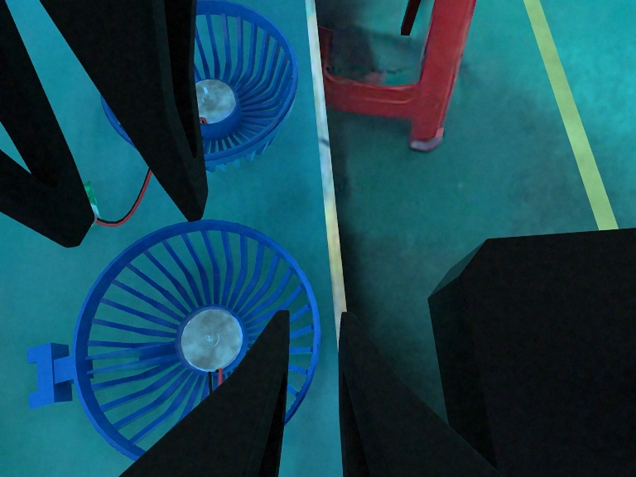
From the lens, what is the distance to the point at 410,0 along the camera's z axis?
1064mm

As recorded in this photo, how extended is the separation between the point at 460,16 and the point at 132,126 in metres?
0.818

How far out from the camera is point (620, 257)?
2.341 feet

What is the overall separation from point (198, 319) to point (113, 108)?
0.107 m

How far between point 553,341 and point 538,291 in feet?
0.268

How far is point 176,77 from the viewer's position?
9.9 cm

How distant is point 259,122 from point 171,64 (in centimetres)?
11.1

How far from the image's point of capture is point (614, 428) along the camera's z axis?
0.626m

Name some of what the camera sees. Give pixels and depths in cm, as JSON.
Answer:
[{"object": "red plastic stool", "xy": [408, 103], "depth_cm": 94.5}, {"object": "silver motor", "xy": [204, 338], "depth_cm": 15.3}]

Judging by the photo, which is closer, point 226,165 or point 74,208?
point 74,208

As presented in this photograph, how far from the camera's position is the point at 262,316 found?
177mm

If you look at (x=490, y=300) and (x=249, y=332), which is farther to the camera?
(x=490, y=300)

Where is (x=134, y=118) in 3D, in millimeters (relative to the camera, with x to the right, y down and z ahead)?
(-34, -22, 76)

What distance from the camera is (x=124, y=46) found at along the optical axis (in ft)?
0.211

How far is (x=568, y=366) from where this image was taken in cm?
65.4

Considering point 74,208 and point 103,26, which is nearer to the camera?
point 103,26

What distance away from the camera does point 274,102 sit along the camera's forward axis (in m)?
0.210

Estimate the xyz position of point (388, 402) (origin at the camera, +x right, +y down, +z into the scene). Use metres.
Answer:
(0.011, 0.026, 0.066)
